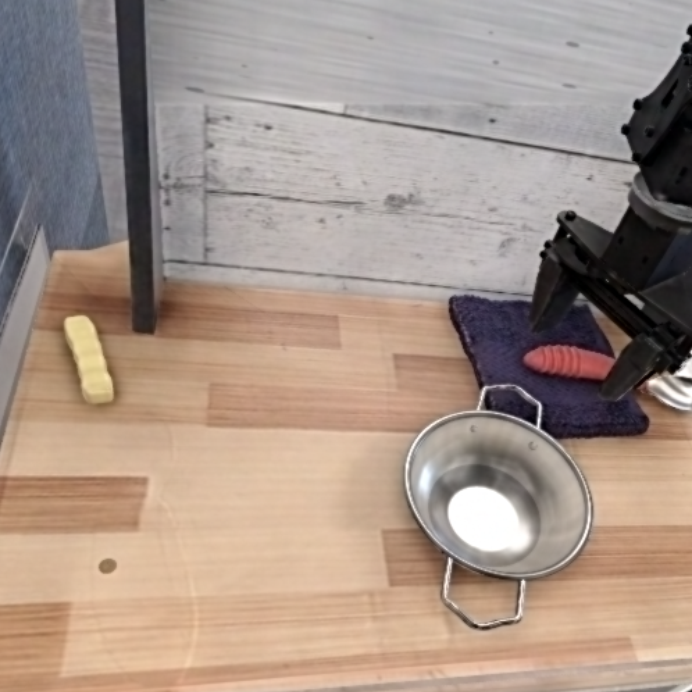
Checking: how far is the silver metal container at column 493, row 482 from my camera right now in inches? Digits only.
13.9
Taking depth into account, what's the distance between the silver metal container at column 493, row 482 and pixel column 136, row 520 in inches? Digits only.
7.0
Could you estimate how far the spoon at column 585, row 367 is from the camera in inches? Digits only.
15.7
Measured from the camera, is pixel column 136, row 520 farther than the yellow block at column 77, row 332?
no
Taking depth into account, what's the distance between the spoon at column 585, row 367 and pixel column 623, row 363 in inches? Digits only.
2.6
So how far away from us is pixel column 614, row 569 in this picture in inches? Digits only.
12.9
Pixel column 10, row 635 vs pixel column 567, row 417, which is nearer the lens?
pixel column 10, row 635
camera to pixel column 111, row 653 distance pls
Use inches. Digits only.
10.7
